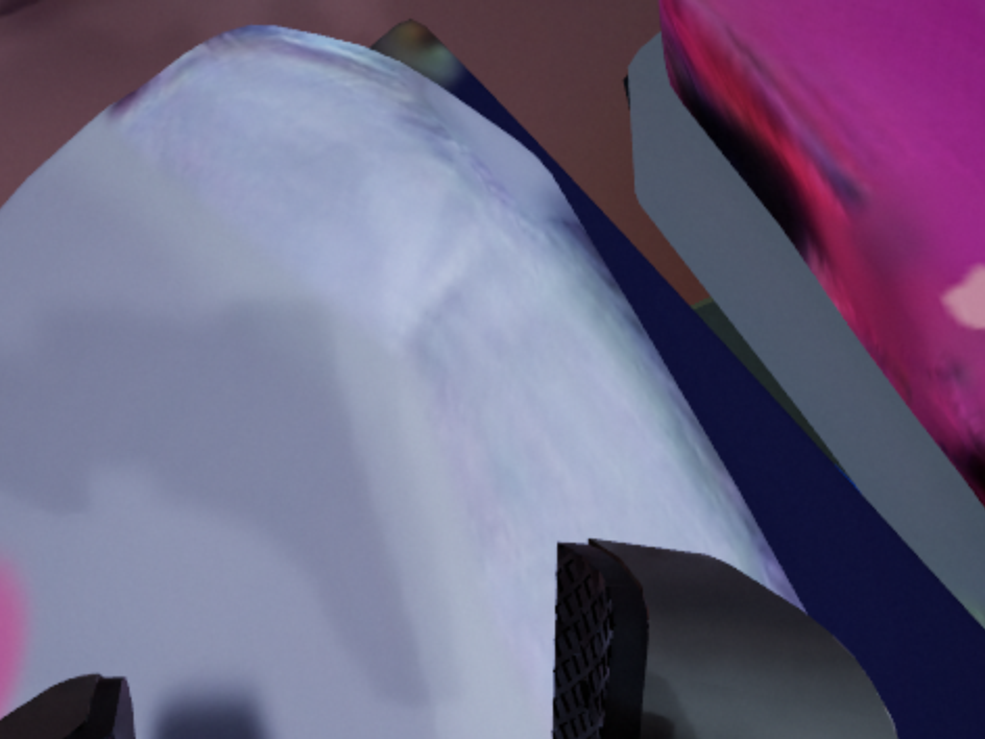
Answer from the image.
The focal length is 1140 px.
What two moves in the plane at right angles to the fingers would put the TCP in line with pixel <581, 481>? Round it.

1 inch right, 0 inches up

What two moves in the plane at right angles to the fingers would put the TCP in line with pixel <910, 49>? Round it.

3 inches right, 3 inches up

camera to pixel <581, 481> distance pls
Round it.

about 7 inches

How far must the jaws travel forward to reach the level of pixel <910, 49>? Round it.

about 4 inches

